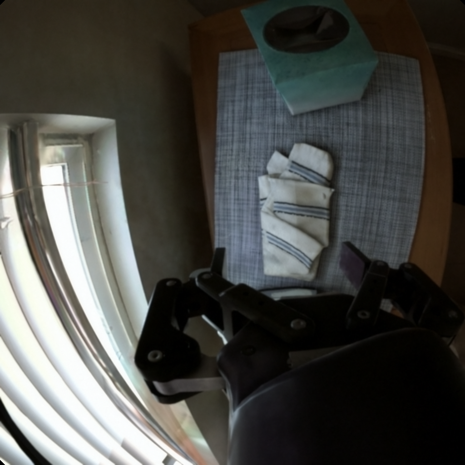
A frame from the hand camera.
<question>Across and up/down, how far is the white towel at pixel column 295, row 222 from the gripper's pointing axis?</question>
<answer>right: 0.051m, down: 0.026m</answer>
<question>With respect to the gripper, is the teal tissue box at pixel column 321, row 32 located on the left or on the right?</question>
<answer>right</answer>
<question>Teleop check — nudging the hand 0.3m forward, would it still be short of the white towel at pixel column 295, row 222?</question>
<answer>nope</answer>
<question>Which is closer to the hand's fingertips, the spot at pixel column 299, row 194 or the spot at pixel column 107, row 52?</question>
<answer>the spot at pixel column 299, row 194</answer>
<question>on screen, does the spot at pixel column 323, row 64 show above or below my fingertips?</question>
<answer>above</answer>
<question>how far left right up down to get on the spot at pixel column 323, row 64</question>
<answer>right: 0.044m, up: 0.163m</answer>
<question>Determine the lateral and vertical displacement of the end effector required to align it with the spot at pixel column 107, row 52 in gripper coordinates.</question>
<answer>left: 0.239m, up: 0.256m</answer>
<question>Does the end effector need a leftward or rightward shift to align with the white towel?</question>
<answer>right</answer>
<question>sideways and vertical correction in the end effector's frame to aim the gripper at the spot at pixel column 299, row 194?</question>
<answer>right: 0.053m, up: 0.016m</answer>
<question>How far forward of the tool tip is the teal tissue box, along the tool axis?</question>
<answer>0.062m</answer>
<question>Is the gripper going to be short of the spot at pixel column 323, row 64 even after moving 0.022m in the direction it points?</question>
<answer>yep</answer>
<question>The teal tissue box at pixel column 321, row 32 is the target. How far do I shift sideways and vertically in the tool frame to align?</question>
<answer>right: 0.053m, up: 0.213m</answer>
